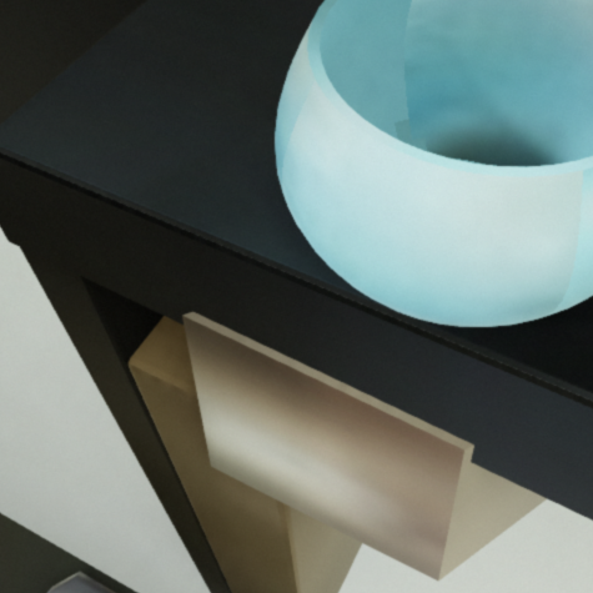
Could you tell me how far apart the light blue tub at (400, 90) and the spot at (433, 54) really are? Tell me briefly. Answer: Close to 0.6 inches.
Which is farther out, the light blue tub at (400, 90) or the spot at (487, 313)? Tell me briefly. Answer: Probably the light blue tub at (400, 90).
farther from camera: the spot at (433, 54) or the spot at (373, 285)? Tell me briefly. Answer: The spot at (433, 54), I'd say.
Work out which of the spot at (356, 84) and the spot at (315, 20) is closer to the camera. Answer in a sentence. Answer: The spot at (315, 20) is in front.
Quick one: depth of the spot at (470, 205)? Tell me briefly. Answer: Roughly 6.0 inches.
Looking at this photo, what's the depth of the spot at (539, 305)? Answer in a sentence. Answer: The spot at (539, 305) sits about 6.7 inches away.
